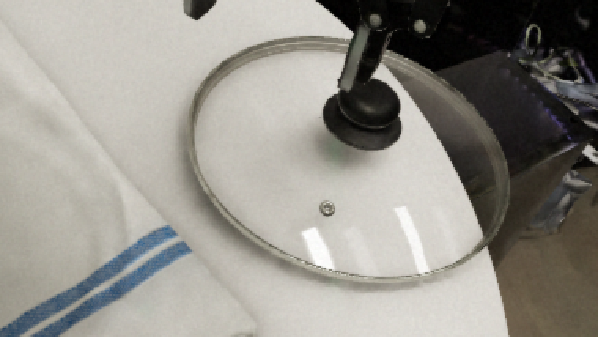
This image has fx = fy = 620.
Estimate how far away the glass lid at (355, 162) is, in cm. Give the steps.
Physical size ≈ 23.7 cm
Edge pixels: (187, 118), (508, 202)
Apparent size = √((508 − 187)² + (202 − 118)²) = 332 px
Distance from the camera = focal length × physical size / apparent size = 620 × 23.7 / 332 = 44.3 cm
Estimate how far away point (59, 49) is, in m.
0.461
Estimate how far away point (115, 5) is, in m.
0.512
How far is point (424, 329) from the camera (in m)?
0.382
